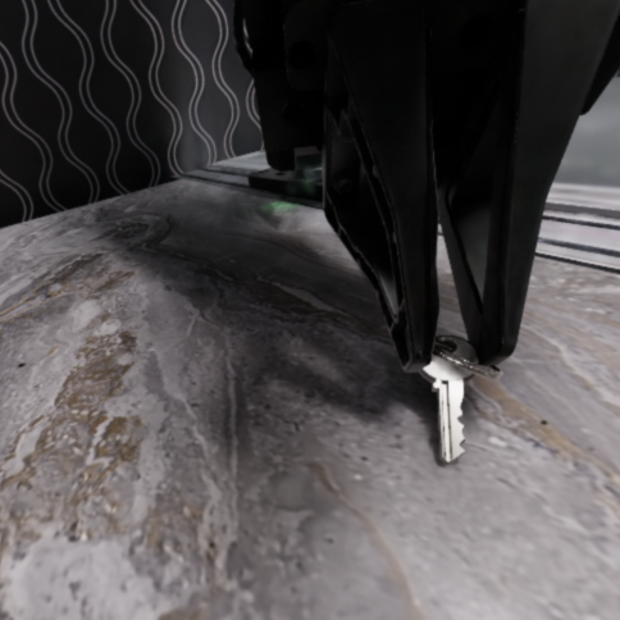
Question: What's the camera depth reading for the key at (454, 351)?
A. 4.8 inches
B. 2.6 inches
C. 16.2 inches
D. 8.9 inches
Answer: A. 4.8 inches

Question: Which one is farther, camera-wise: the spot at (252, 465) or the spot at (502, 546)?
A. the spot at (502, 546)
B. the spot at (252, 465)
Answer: B. the spot at (252, 465)

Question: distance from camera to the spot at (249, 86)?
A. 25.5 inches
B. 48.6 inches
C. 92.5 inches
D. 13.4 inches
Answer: A. 25.5 inches

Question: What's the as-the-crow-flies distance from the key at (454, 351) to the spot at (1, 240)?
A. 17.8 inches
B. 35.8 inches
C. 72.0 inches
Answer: A. 17.8 inches

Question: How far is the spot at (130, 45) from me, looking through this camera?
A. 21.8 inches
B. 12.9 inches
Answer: A. 21.8 inches

